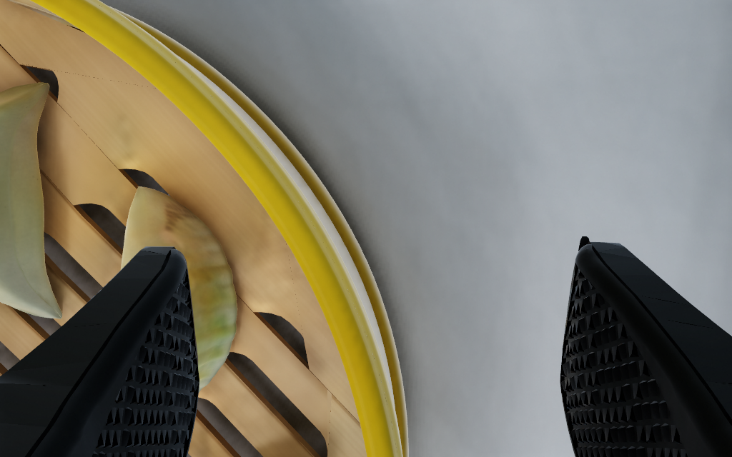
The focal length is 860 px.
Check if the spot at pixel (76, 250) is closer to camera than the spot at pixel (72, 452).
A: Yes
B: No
B
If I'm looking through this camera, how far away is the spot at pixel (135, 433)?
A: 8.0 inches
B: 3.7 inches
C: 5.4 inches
B
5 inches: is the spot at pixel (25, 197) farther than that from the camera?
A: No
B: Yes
B
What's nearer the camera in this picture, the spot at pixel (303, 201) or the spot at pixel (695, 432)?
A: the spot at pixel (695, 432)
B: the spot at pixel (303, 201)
A
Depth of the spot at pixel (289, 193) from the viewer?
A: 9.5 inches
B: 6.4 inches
B
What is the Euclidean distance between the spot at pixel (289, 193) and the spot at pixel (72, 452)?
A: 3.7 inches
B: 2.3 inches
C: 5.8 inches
A
